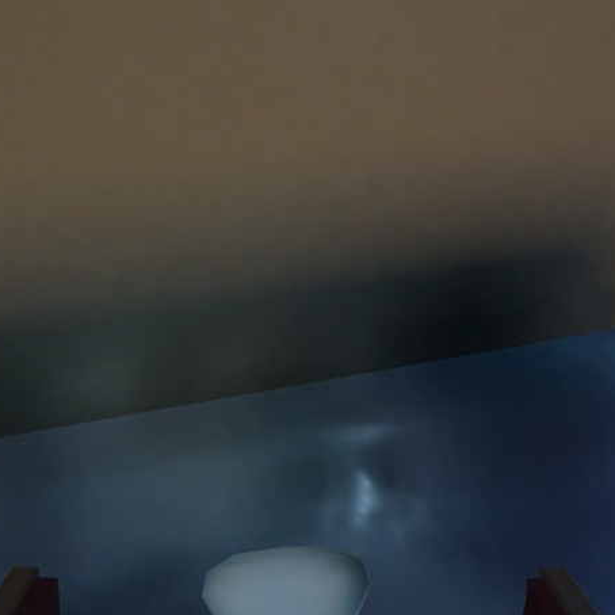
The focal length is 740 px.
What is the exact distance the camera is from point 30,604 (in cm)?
9.5

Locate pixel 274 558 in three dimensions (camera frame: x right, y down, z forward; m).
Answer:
(-0.007, 0.052, 0.157)

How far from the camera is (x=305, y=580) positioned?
153 mm

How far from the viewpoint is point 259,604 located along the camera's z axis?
152mm

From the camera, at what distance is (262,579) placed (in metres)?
0.153

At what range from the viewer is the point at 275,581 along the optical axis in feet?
0.500

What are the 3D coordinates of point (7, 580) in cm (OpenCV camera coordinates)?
(-3.9, 3.5, 9.8)

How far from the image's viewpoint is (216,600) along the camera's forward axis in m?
0.158

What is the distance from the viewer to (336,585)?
0.508ft

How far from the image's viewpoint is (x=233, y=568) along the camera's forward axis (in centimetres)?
15.8

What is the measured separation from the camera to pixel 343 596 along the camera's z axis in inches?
6.15
